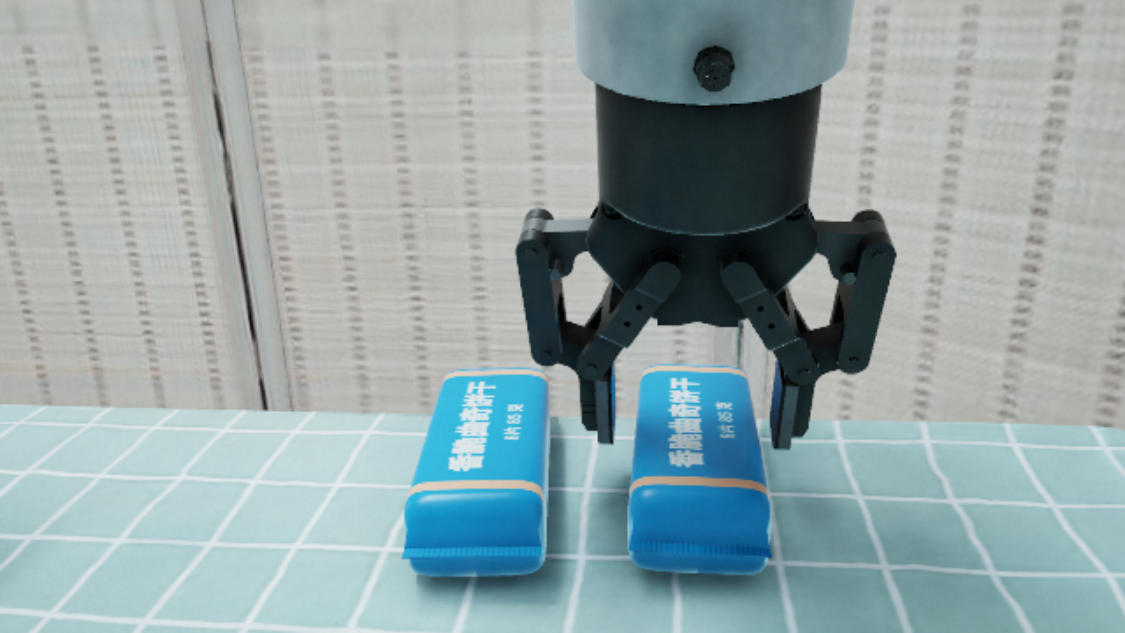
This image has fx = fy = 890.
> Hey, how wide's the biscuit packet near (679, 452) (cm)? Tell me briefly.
About 5.1 centimetres, judging by the image.
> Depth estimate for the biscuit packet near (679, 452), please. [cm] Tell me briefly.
It's about 35.6 centimetres away.
